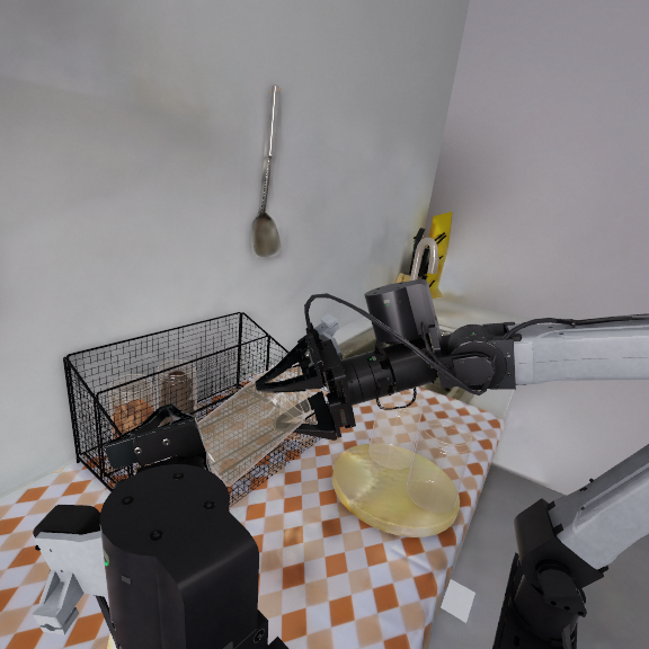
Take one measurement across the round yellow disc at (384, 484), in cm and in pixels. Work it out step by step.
True size: about 21.1 cm
Endpoints: (348, 448), (434, 534)
Size in pixels = sqrt((434 - 348)^2 + (534 - 448)^2) = 122 px
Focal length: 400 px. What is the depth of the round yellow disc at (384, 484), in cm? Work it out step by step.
Distance from the camera = focal length * true size / size in pixels = 400 * 21.1 / 122 = 69.2 cm
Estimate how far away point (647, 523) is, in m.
0.412
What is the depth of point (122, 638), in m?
0.174
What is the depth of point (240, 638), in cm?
17.0
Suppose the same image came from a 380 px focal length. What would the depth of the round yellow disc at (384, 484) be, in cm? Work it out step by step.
Distance from the camera = focal length * true size / size in pixels = 380 * 21.1 / 122 = 65.7 cm
